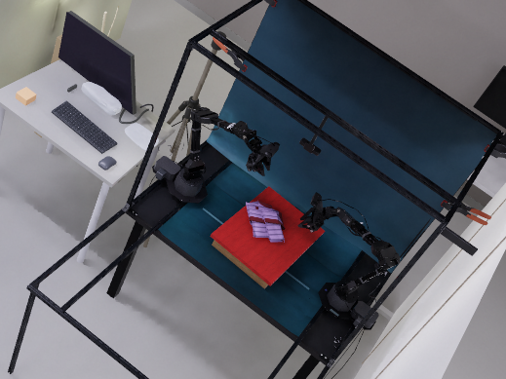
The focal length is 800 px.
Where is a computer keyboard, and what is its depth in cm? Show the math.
Location: (62, 113)
Edges: (58, 106), (110, 149)
Size in pixels = √((110 − 58)² + (149 − 106)²) = 67 px
Actual size ≈ 36.2 cm
Distance from the camera = focal length × actual size ÷ size in pixels = 800 × 36.2 ÷ 67 = 432.2 cm
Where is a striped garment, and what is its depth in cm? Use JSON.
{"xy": [266, 220], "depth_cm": 387.2}
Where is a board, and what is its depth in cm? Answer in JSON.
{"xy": [231, 235], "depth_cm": 378.3}
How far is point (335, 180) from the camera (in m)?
3.998
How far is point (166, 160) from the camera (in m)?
3.972
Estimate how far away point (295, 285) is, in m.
3.823
